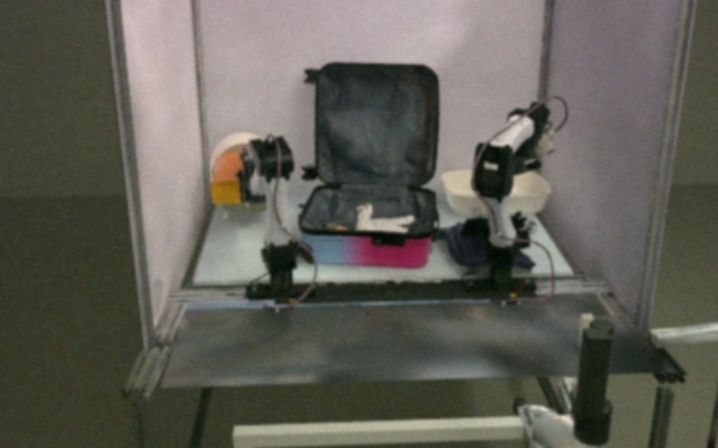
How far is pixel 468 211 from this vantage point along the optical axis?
2.83 meters

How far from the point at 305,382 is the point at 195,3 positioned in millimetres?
1438

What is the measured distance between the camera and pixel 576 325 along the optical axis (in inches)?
83.94

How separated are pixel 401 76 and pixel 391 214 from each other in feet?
1.53

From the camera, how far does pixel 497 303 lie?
2.24m

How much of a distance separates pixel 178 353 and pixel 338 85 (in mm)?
1205

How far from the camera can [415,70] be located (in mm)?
2742

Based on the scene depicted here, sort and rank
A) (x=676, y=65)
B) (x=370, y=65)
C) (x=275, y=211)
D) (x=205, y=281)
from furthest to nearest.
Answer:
1. (x=370, y=65)
2. (x=205, y=281)
3. (x=275, y=211)
4. (x=676, y=65)

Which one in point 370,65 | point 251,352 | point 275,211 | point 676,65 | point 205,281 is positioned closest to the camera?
point 676,65

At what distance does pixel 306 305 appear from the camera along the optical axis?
2.23 m

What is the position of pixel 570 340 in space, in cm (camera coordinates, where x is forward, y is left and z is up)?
(206.0, -52.8, -28.9)

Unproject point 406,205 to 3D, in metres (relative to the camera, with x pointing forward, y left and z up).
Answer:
(2.771, -0.159, 0.061)

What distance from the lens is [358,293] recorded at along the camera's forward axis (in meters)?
2.30

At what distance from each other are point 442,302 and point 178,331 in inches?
27.70

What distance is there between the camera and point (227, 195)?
8.686 feet

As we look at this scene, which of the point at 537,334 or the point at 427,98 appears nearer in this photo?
the point at 537,334

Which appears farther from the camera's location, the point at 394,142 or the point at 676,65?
the point at 394,142

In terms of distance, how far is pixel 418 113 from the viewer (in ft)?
9.29

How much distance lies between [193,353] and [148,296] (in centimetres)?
17.7

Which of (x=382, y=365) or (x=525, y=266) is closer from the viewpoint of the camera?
(x=382, y=365)

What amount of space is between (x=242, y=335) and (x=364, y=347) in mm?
314

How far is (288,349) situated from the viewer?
6.636ft

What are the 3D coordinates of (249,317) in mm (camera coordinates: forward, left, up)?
(2175, 288, -246)
